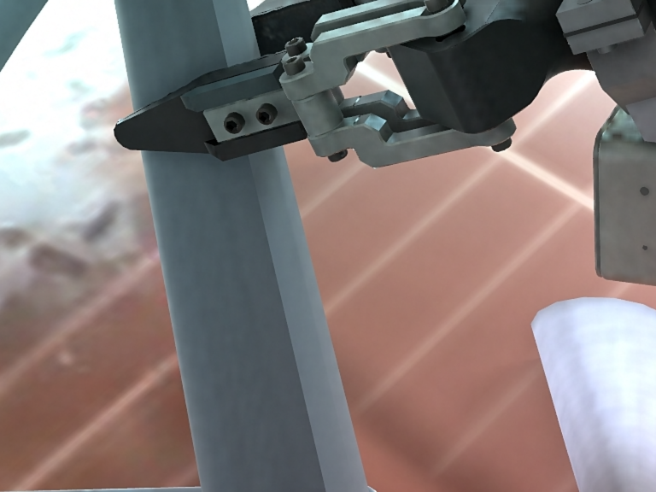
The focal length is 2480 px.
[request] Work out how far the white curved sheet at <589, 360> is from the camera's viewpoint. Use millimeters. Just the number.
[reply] 912
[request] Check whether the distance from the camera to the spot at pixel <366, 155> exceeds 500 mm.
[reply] Yes.
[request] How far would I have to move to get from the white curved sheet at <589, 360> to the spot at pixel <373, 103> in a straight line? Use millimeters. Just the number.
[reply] 309
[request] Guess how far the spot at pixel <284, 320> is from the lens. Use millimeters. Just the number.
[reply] 694
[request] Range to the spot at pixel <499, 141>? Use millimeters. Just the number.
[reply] 600
